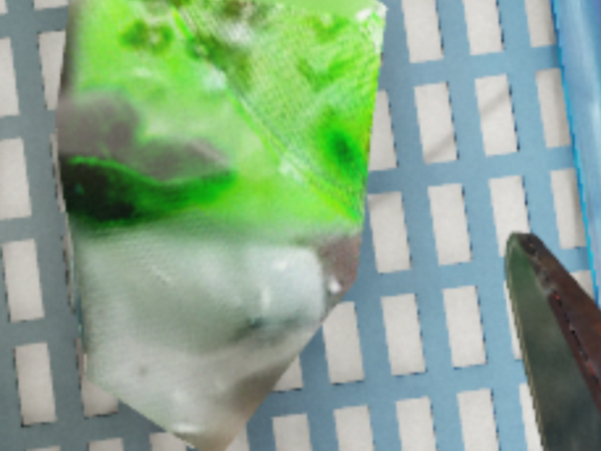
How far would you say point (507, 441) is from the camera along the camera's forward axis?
0.913 ft

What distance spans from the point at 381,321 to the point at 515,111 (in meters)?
0.066

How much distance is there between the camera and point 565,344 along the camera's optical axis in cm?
10.9

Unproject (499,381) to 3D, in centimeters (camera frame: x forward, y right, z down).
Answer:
(27.7, 5.2, 4.1)

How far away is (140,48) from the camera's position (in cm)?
20.1

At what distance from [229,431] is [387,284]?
0.065 m

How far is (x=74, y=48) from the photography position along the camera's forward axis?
0.659ft

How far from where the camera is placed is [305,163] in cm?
20.8

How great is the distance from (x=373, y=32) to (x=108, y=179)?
2.49 inches

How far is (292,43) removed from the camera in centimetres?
20.7

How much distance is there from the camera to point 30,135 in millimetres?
265

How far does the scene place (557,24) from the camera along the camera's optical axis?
10.57 inches

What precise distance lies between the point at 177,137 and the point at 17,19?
0.089 m

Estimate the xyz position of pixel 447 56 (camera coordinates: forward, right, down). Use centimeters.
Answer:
(27.3, 3.9, -4.5)

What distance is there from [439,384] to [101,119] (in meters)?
0.124

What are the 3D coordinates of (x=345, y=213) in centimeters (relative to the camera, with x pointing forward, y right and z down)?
(22.1, 0.9, -0.3)

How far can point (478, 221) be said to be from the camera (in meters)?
0.275
